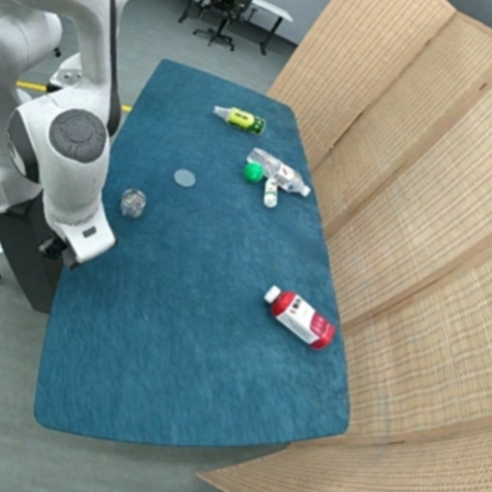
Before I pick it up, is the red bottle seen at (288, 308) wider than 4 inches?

Nope

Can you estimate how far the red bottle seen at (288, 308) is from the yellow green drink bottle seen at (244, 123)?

Roughly 28.1 inches

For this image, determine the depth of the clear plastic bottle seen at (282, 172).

Roughly 37.1 inches

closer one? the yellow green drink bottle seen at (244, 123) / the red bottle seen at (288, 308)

The red bottle

